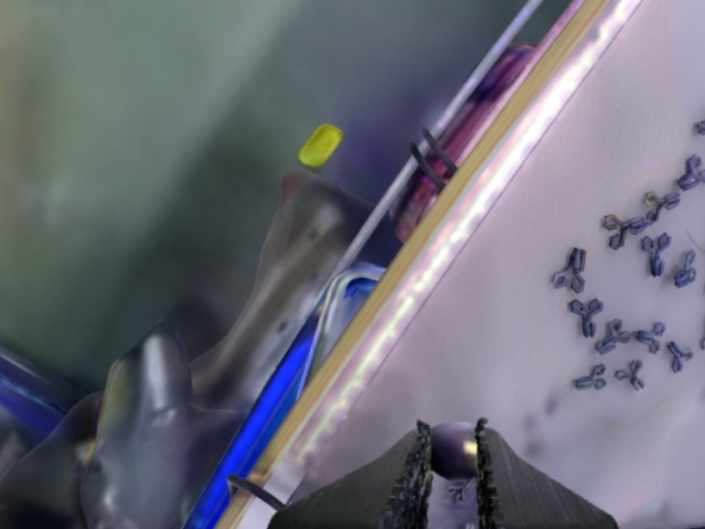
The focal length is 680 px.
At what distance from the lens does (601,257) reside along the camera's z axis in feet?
0.72

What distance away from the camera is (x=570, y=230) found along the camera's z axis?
0.22 meters

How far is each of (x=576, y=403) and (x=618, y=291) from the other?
0.149 ft

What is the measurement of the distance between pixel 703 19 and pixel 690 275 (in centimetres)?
9.1

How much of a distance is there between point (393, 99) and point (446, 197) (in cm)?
74.3

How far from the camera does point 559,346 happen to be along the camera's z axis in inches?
9.01

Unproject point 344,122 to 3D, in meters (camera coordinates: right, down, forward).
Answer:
(-0.014, -0.195, 0.935)

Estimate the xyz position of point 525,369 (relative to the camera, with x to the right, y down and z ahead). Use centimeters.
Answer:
(6.0, 3.6, 22.9)

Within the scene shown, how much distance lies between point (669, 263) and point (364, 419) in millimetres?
121

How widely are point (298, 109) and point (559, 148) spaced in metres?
0.75

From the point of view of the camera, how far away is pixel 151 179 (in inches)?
36.12

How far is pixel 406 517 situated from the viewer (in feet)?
0.41

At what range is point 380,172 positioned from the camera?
964 millimetres

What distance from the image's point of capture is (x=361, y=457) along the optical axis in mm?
230

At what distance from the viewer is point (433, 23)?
2.984 ft

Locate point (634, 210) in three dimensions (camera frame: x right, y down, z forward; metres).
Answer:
(0.095, -0.020, 0.217)

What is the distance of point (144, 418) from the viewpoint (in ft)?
1.92
